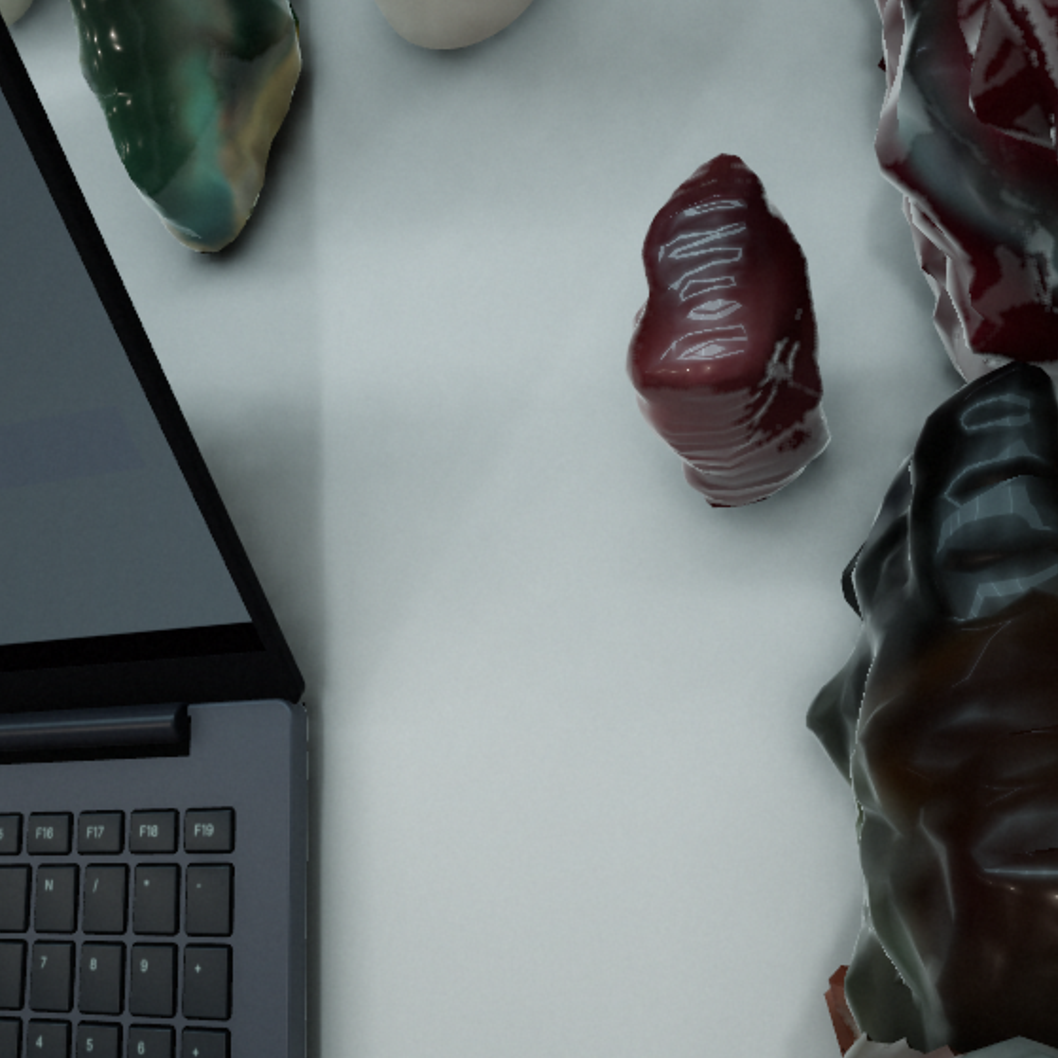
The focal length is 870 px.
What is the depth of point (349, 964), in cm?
21.3
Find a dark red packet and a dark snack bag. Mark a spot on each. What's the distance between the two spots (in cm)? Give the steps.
Dark red packet: at (697, 356), depth ≈ 15.1 cm
Dark snack bag: at (983, 716), depth ≈ 12.7 cm
Difference in the image plane ≈ 6.9 cm
Depth difference = 15.1 − 12.7 = 2.4 cm
Straight-line distance = √(difference in the image plane² + depth difference²) = √(6.9² + 2.4²) = 7.3 cm
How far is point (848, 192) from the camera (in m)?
0.209
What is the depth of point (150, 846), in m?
0.216
